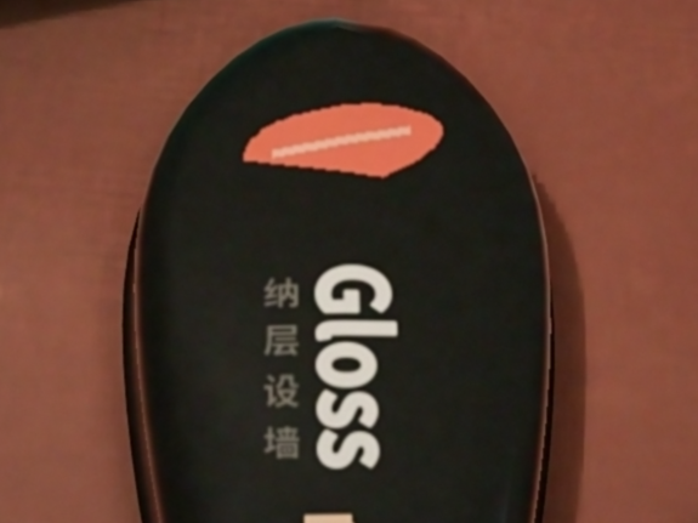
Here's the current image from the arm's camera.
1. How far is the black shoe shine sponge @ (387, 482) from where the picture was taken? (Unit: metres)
0.164m.
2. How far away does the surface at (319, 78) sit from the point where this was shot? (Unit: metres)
0.183m.
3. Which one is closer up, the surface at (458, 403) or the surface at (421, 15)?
The surface at (458, 403).
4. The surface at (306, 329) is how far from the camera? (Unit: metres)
0.170m.
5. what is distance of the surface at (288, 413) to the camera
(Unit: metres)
0.166m.
